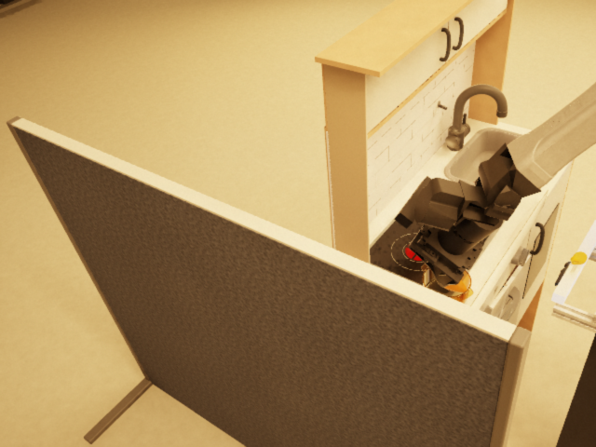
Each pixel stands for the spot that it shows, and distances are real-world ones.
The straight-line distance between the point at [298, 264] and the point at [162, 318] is 0.62m.
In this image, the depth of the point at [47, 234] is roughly 2.44m.
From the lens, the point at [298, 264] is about 0.87m away.
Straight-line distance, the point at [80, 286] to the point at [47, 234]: 0.38m.
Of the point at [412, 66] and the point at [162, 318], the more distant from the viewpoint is the point at [162, 318].
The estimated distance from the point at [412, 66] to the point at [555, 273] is 1.27m.
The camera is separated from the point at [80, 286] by 2.19m.
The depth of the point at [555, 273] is 2.04m.
